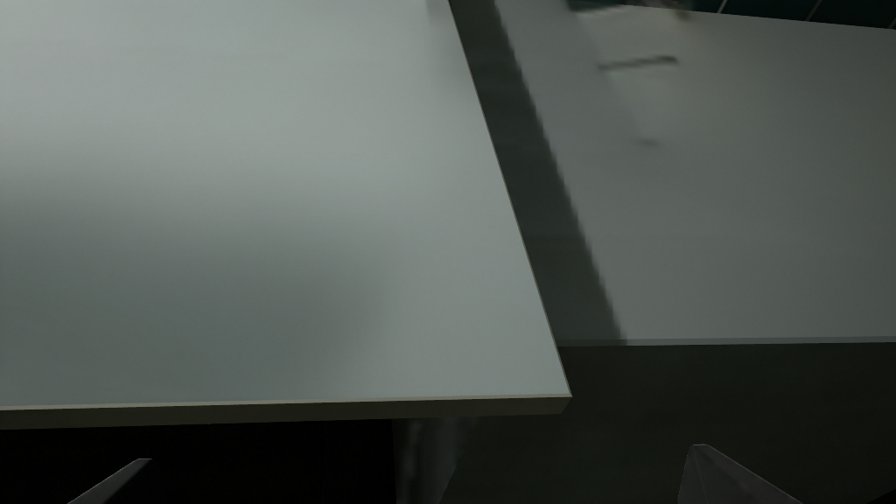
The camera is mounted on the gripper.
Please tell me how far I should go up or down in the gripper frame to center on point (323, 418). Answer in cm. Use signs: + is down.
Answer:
9.8
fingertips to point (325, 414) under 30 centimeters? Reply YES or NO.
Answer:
YES
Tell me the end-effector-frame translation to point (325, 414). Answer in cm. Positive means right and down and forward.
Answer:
-4.2, 9.4, 13.4
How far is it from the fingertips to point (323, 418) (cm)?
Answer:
17.3
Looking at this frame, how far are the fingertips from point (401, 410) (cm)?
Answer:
16.8
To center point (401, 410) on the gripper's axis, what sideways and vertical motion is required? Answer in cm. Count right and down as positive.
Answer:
-1.1, 9.6
